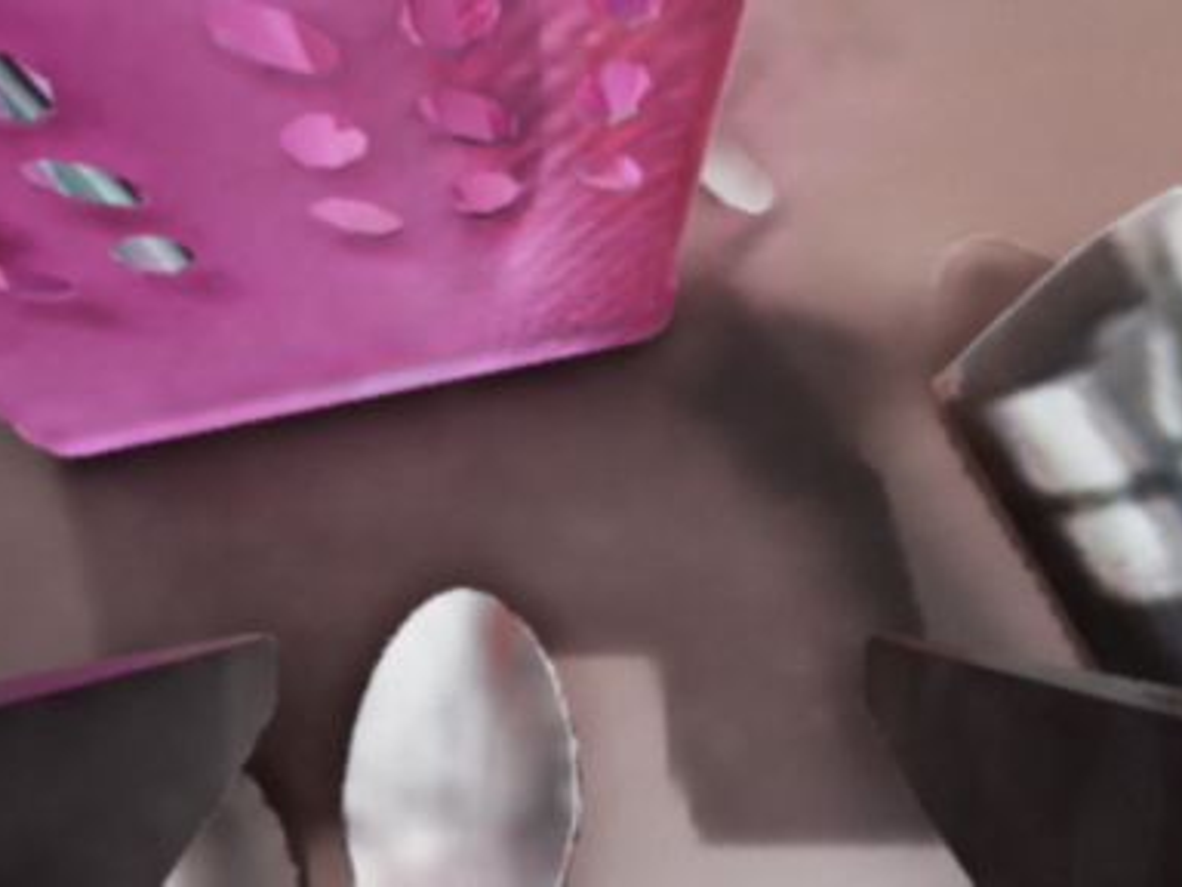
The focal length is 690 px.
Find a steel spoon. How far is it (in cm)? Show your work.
Location: (454, 728)
Endpoints: (347, 737), (574, 737)
Size in pixels = 574 - 347 = 227 px
Physical size ≈ 3.7 cm
Depth = focal length · physical size / size in pixels = 690 · 3.7 / 227 = 11.2 cm
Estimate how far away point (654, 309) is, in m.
0.14
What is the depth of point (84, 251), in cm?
8.7
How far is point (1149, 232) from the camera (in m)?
0.11
